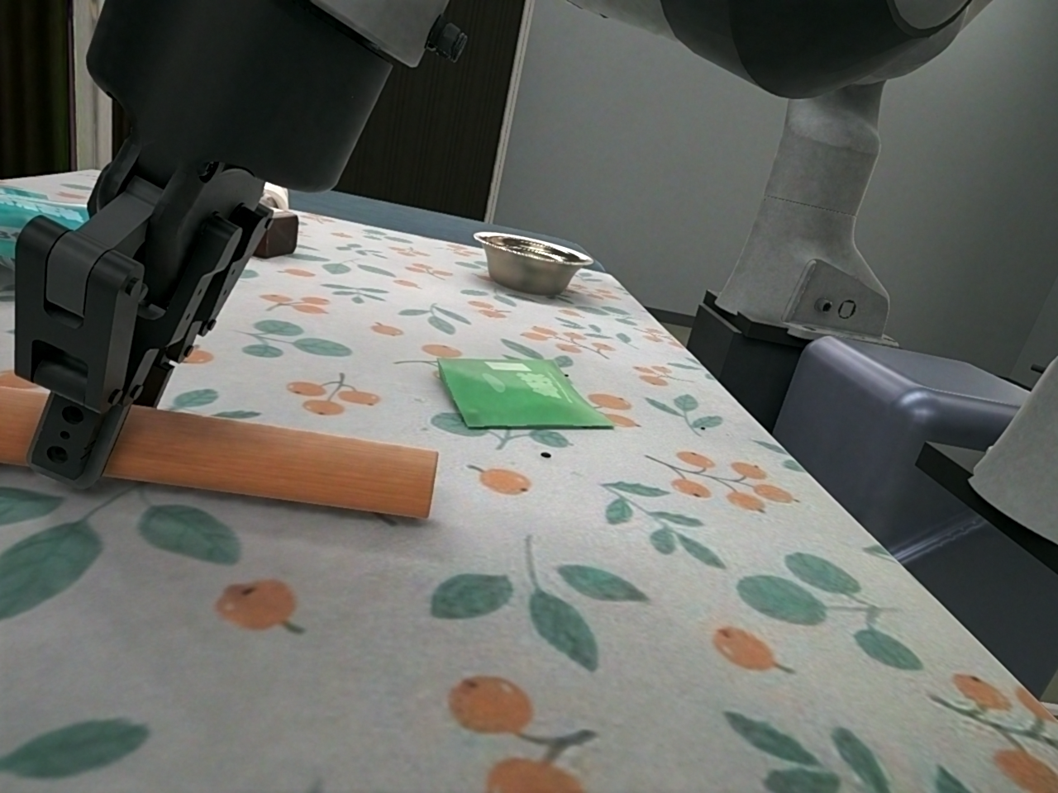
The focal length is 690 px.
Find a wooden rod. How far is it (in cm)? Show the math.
Location: (287, 452)
Edges: (266, 497), (275, 426)
Size in the image = sqrt((275 - 266)^2 + (497 - 426)^2) = 72 px
Actual size ≈ 2.6 cm
Distance = focal length * actual size / size in the image = 690 * 2.6 / 72 = 24.9 cm
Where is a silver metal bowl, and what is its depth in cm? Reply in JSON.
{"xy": [541, 278], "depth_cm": 72.1}
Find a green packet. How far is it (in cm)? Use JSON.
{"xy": [498, 396], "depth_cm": 40.1}
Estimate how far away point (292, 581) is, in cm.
22.5
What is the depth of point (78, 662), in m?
0.178
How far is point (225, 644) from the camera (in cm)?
19.4
